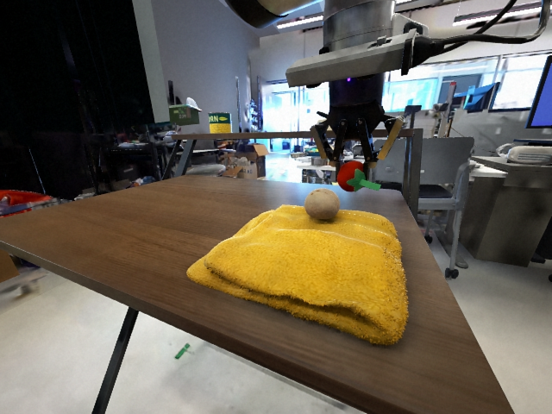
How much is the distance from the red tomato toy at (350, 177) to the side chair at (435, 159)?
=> 41.9 inches.
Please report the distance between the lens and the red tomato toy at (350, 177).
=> 13.6 inches.
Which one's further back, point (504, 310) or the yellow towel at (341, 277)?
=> Point (504, 310).
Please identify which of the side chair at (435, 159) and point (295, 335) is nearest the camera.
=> Point (295, 335).
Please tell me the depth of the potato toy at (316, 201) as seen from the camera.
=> 9.3 inches.
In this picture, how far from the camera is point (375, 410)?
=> 4.2 inches.
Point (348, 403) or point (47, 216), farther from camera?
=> Point (47, 216).
